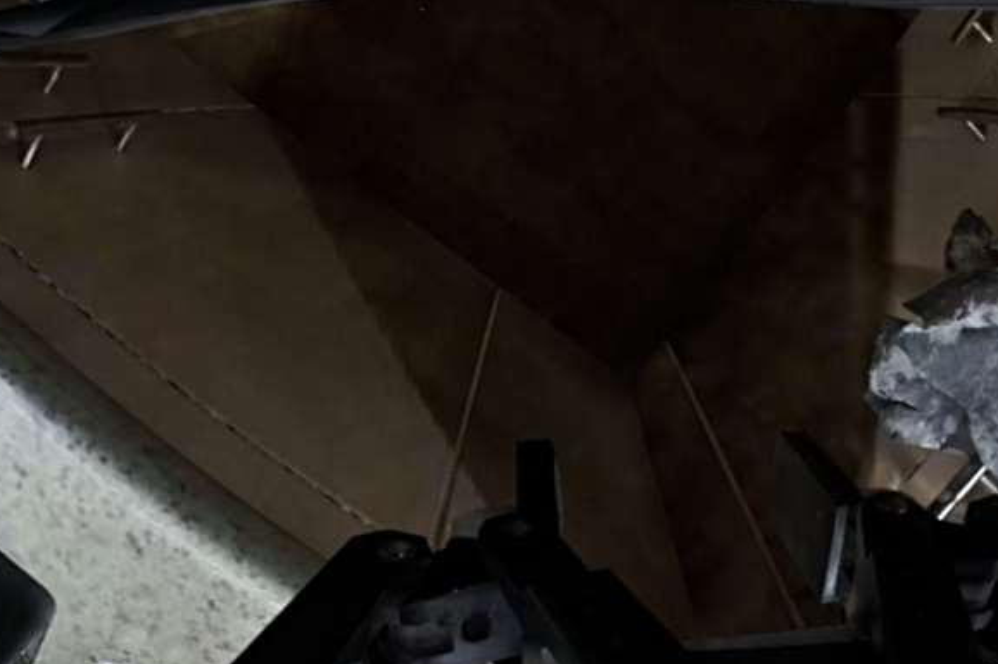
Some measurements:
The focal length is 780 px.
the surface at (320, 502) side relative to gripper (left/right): Left.
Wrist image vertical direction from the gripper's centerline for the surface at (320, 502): Down.
